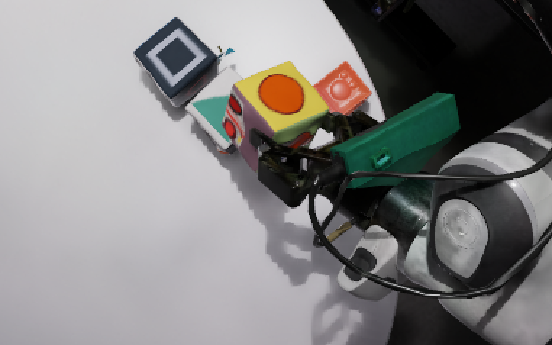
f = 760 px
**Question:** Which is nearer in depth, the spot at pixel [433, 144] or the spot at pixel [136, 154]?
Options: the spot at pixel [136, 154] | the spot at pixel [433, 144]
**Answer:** the spot at pixel [433, 144]

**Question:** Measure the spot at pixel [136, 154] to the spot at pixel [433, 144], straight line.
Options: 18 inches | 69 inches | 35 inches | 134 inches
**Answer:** 18 inches

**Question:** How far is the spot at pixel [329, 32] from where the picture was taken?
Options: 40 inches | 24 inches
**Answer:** 40 inches

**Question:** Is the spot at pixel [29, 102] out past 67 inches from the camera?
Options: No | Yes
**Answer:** No

